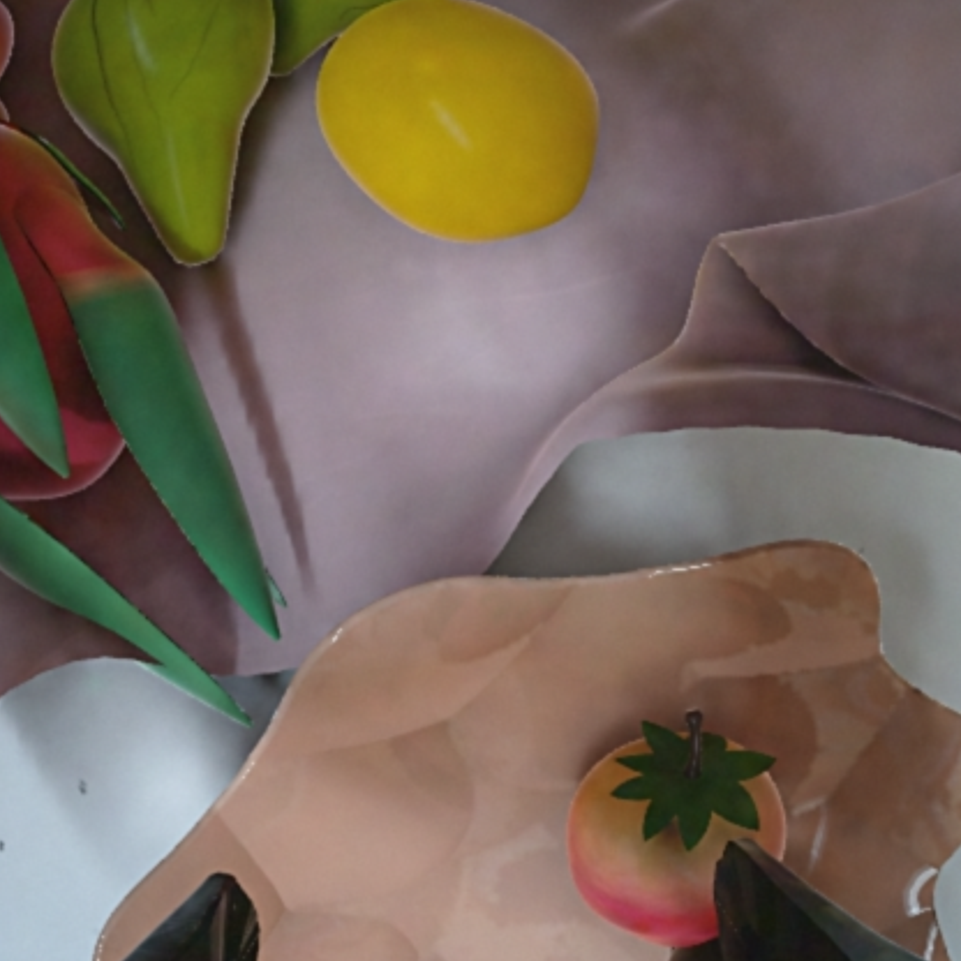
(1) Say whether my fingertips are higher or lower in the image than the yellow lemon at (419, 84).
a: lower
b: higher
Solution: a
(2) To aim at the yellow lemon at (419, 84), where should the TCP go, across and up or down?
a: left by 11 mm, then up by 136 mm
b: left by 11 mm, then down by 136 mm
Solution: a
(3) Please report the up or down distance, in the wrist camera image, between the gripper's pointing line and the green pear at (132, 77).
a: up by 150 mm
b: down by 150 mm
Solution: a
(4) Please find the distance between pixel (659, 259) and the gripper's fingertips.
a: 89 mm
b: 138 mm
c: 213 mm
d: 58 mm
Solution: b
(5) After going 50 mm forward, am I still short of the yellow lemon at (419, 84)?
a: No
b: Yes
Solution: b
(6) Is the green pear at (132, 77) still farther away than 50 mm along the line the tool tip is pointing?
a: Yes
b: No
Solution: a
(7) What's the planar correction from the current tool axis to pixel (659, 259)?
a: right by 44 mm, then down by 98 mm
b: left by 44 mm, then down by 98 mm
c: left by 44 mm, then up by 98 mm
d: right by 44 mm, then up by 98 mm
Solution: d
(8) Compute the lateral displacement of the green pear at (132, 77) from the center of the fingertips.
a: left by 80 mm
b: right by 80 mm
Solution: a
